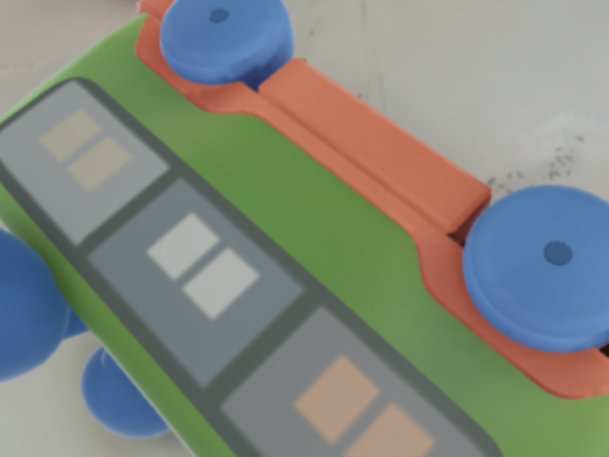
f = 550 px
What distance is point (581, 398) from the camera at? 6.3cm
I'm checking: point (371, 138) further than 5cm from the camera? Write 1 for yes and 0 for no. 1
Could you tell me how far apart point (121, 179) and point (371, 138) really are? 4.0cm
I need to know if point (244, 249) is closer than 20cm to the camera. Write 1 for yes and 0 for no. 1
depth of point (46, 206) 9.1cm
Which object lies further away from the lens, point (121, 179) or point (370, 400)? point (121, 179)
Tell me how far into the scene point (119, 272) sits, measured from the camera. 8.2cm
